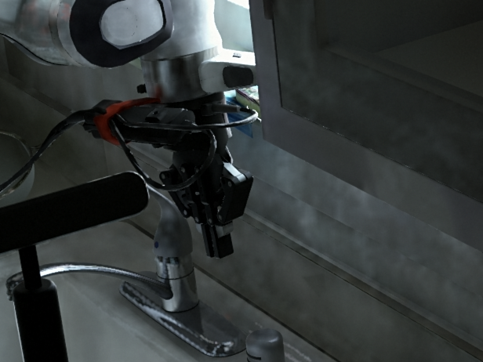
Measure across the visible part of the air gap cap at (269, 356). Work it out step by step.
Physical span ≈ 4.1 cm
Edge pixels: (247, 361), (284, 354)
Span in pixels = √((284 − 247)² + (361 − 354)²) = 38 px
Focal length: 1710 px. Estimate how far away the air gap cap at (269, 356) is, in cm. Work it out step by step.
Distance from the camera = focal length × physical span / span in pixels = 1710 × 4.1 / 38 = 184.5 cm
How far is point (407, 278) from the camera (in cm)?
183.2
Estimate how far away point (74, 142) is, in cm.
253.3
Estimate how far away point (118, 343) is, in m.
2.108
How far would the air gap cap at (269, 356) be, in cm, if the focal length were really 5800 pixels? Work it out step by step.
Distance from the camera = focal length × physical span / span in pixels = 5800 × 4.1 / 38 = 625.8 cm
